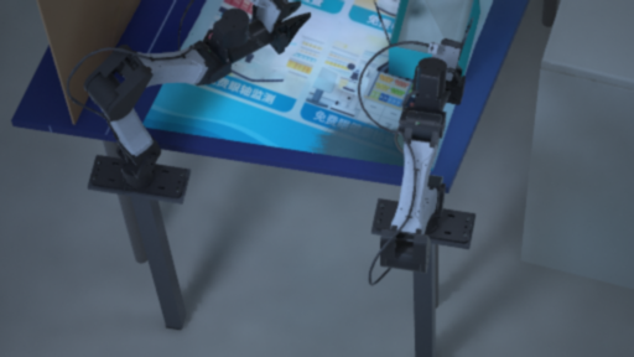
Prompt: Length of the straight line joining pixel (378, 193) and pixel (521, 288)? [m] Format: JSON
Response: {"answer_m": 0.44}

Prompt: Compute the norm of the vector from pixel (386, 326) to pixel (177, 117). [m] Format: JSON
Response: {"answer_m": 0.88}

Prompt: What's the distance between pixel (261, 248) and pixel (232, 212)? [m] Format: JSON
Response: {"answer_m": 0.13}

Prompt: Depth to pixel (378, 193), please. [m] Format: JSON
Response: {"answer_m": 5.50}

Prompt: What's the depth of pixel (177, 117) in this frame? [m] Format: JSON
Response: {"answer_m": 4.78}

